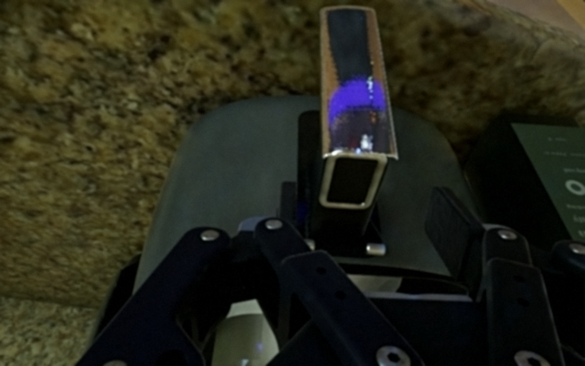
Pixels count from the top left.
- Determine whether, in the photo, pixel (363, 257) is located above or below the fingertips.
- Pixel (363, 257) appears below the fingertips in the photo.
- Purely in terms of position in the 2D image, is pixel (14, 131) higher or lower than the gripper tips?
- Pixel (14, 131) is higher in the 2D image.
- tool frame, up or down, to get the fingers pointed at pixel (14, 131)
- Shift down.
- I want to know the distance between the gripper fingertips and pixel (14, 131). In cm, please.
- The fingertips are 33 centimetres from pixel (14, 131).
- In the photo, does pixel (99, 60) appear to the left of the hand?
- Yes.
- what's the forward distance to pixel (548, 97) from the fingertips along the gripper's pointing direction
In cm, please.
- 15 centimetres ahead.
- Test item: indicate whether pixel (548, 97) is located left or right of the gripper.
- That's right.
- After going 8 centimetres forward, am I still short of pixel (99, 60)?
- Yes.
